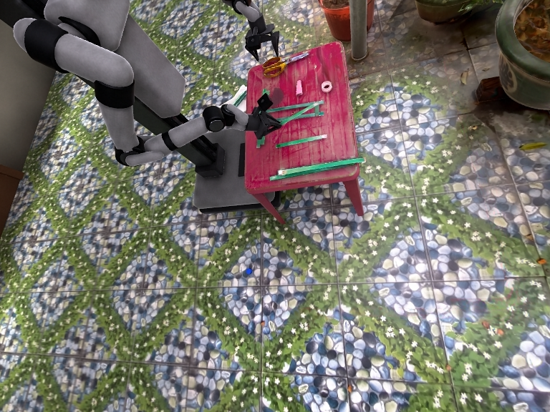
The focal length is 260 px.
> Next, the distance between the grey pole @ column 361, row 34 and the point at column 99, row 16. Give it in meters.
1.323
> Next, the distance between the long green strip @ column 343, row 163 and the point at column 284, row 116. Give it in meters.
0.332
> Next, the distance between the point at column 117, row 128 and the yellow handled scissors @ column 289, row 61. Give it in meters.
0.758
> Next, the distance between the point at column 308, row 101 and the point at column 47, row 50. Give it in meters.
0.787
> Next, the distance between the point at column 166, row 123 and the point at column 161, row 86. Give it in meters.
0.217
